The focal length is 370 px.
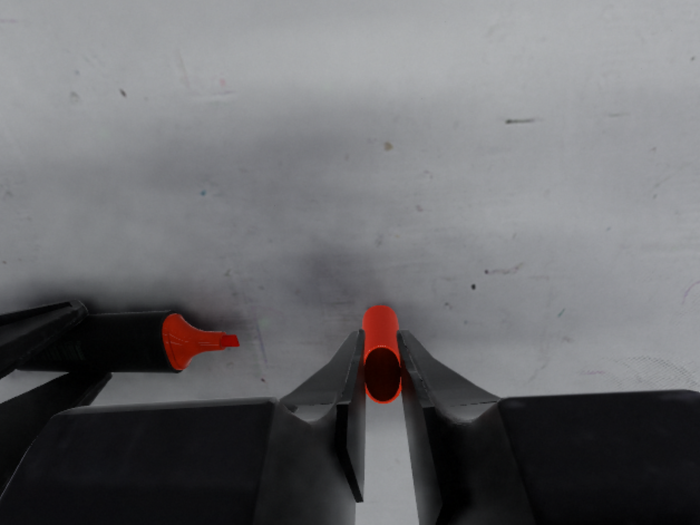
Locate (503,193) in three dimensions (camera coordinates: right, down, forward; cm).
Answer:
(6.0, -2.7, 14.4)

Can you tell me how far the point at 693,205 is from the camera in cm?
14.0

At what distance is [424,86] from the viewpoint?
133mm

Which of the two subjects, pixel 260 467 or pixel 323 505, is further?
pixel 323 505

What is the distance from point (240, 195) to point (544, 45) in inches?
4.77

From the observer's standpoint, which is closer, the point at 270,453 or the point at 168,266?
the point at 270,453

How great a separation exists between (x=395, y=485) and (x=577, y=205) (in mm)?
173

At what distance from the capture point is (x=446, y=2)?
4.88 inches

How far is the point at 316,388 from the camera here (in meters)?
0.090

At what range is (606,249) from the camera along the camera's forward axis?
0.487 feet

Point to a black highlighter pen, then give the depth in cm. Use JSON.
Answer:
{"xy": [136, 338], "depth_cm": 15.6}

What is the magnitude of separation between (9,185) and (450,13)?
0.176 m

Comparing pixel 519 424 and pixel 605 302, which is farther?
pixel 605 302

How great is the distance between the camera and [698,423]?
0.105ft

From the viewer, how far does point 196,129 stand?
144 millimetres

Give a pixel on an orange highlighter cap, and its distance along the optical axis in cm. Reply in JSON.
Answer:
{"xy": [382, 346], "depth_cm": 12.9}

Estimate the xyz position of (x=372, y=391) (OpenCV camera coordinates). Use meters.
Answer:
(0.009, 0.048, 0.136)

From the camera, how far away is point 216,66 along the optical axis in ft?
0.446

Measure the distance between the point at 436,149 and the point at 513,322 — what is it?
3.30 inches
